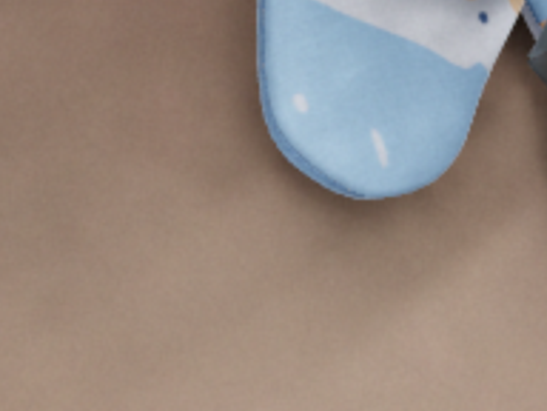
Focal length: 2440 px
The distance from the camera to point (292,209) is 47.9 cm.
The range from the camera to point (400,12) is 47.9 cm.
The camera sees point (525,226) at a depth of 50.0 cm.
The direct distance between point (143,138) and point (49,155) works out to 1.9 cm.
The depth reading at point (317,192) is 48.2 cm.
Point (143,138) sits 46.9 cm from the camera.
